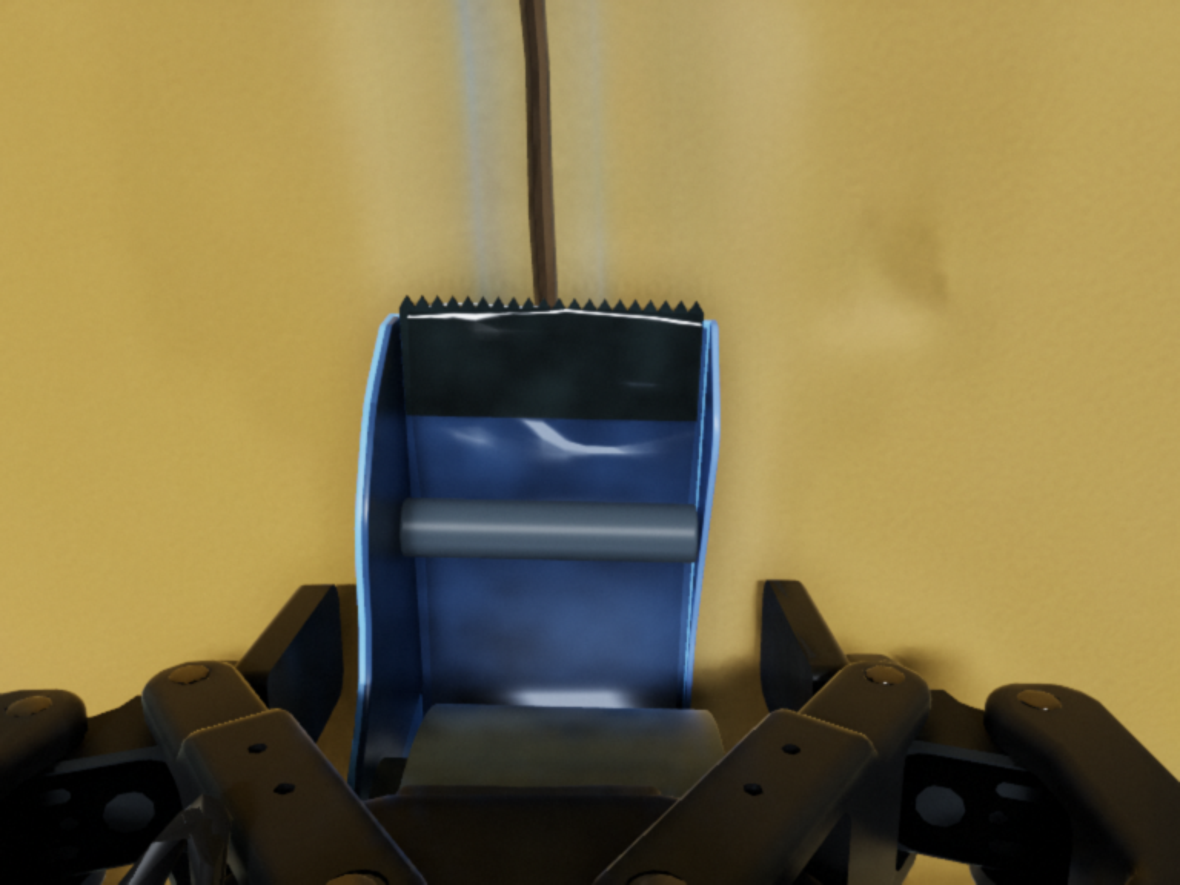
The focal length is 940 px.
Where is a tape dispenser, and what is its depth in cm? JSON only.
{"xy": [603, 510], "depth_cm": 16.1}
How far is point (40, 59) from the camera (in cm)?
14.5
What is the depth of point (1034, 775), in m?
0.114
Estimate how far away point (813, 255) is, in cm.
15.7
